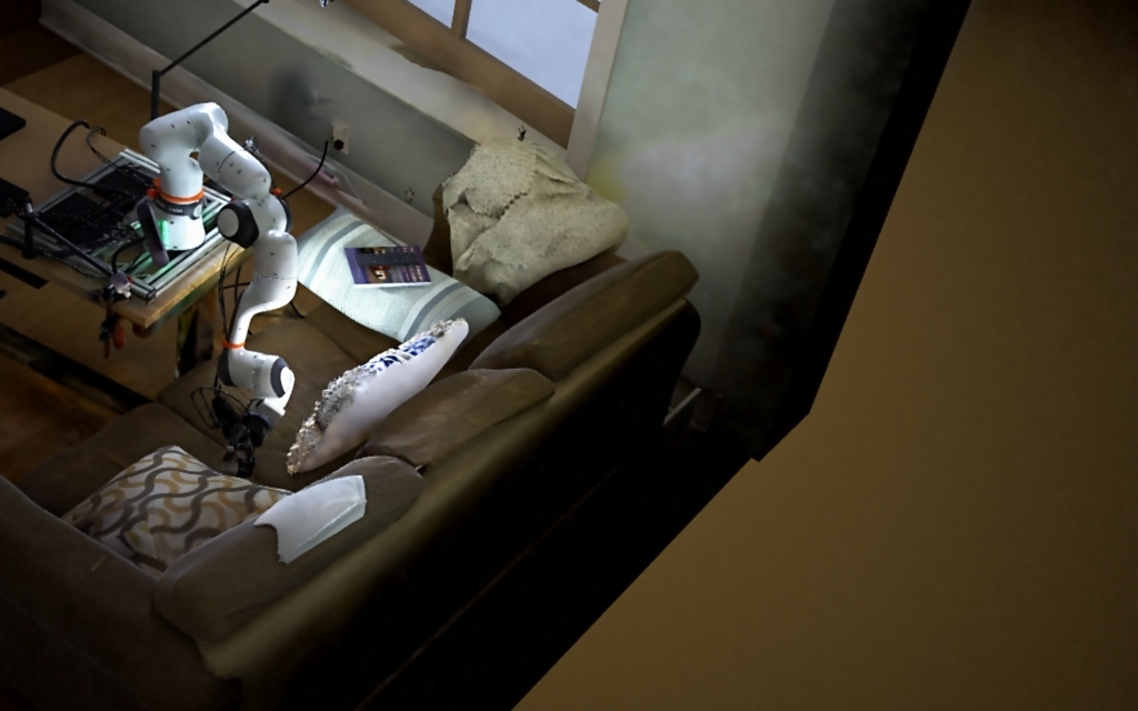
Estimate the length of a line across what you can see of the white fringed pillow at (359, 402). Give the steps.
True size ≈ 57.4 cm
Endpoints: (289, 452), (468, 327)
Size in the image = sqrt((468 - 289)^2 + (452 - 327)^2) = 218 px
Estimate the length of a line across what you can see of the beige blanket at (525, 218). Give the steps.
True size ≈ 45.9 cm
Endpoints: (488, 140), (552, 273)
Size in the image = sqrt((552 - 488)^2 + (273 - 140)^2) = 148 px
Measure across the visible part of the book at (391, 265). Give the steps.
True size ≈ 22.9 cm
Endpoints: (349, 268), (425, 264)
Size in the image = sqrt((425 - 349)^2 + (268 - 264)^2) = 76 px
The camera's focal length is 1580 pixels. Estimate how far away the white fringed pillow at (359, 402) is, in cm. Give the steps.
Distance = focal length * true size / size in the image = 1580 * 57.4 / 218 = 416.0 cm
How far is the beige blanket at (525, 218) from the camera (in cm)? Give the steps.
Distance = focal length * true size / size in the image = 1580 * 45.9 / 148 = 490.0 cm
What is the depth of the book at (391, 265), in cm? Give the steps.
Distance = focal length * true size / size in the image = 1580 * 22.9 / 76 = 476.1 cm
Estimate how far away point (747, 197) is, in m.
4.812
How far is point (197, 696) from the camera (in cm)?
331.5
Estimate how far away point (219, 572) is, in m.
3.302
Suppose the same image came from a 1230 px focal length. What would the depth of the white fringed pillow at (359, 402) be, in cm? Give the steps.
Distance = focal length * true size / size in the image = 1230 * 57.4 / 218 = 323.9 cm
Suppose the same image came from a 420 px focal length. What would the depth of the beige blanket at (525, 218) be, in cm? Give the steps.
Distance = focal length * true size / size in the image = 420 * 45.9 / 148 = 130.3 cm
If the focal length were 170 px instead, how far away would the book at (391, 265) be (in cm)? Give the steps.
Distance = focal length * true size / size in the image = 170 * 22.9 / 76 = 51.2 cm
